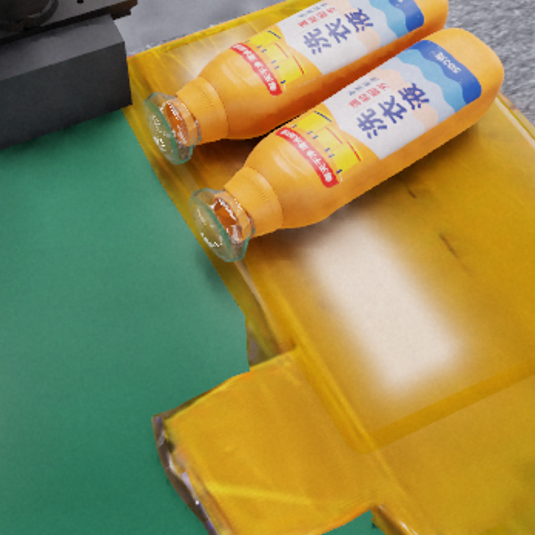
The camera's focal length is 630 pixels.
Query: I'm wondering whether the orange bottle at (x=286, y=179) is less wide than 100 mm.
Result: yep
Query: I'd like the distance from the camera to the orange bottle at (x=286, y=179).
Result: It's roughly 487 mm from the lens.
